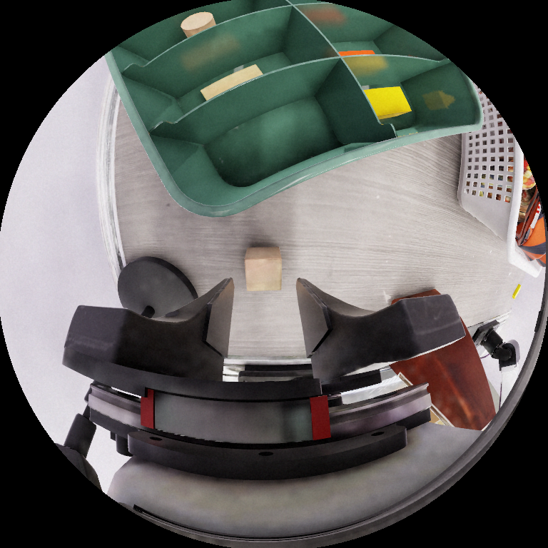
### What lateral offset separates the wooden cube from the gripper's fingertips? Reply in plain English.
Something like 0.5 cm right.

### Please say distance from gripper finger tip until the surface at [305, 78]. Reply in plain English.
Estimated at 14.5 cm.

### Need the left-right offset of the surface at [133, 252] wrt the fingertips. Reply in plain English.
I'd say 14.7 cm left.

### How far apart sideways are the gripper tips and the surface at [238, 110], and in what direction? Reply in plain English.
1.4 cm left.

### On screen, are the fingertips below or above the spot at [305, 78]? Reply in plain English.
The fingertips appear below the spot at [305, 78] in the image.

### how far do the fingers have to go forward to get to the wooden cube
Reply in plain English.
1.5 cm ahead.

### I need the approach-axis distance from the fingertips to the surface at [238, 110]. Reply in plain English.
Around 6.3 cm to go.

